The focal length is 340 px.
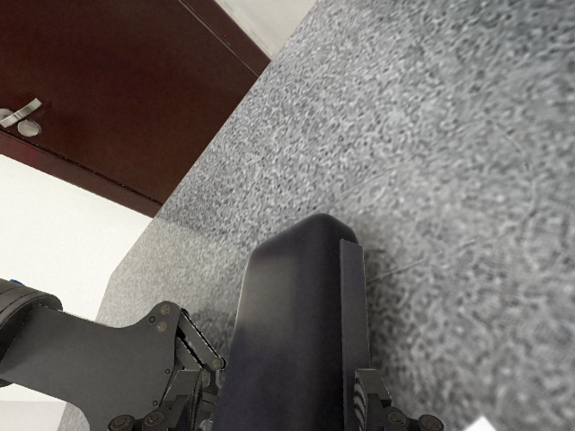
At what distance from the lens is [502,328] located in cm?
14.1

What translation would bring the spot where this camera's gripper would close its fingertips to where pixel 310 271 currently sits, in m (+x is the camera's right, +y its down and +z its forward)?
(0.014, -0.042, 0.017)

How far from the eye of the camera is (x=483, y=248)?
15.7 centimetres

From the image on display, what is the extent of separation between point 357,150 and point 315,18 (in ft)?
0.587

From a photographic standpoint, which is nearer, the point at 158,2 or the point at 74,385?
the point at 74,385

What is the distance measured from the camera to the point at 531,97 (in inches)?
6.64

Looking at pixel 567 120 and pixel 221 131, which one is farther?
pixel 221 131

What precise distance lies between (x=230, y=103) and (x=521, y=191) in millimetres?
1220

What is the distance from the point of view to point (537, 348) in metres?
0.131

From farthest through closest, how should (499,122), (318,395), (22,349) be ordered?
(22,349)
(499,122)
(318,395)

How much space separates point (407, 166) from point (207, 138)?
1.187m

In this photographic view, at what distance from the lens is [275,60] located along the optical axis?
0.351 metres

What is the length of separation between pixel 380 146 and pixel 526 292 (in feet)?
0.380

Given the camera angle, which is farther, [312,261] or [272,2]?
[272,2]

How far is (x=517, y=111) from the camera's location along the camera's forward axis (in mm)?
171

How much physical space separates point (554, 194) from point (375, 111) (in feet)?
0.393

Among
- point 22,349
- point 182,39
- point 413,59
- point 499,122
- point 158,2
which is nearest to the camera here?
point 499,122

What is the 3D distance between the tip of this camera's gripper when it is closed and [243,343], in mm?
44

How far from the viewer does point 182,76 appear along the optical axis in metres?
1.139

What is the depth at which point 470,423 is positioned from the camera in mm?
136

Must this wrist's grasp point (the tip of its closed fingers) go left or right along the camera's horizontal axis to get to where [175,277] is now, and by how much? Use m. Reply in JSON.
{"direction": "left", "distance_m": 0.101}

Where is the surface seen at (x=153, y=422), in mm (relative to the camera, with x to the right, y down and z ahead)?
(-42, 65, 106)

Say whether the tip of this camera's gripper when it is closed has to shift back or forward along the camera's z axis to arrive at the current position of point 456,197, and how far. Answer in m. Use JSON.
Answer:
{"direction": "forward", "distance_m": 0.037}

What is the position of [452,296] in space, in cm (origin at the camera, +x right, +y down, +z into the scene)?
(7.6, 3.8, 15.8)

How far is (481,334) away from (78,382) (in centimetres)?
20.9

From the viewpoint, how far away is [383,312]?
0.579 ft

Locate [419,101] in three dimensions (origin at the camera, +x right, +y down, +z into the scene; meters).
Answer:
(0.082, -0.071, 0.212)
